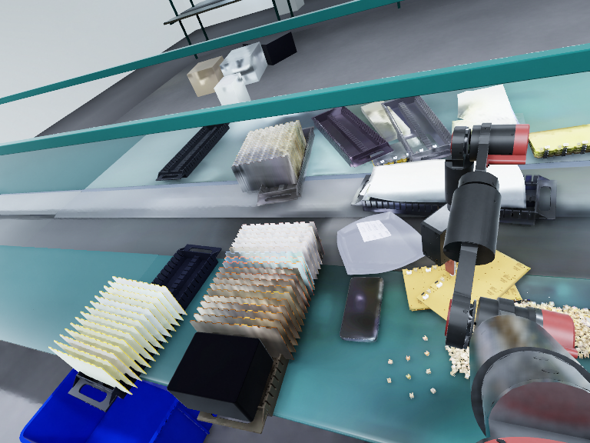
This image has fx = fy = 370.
narrower than 20 cm, the black box at x=233, y=378? True or false?
Answer:
true
The black box at x=233, y=378 or the white sheet at x=413, y=178: which one is farther away from the camera?
Answer:
the white sheet
Find the depth of the translucent plastic bag at x=368, y=236. [centimetres]
Answer:
91.7 cm
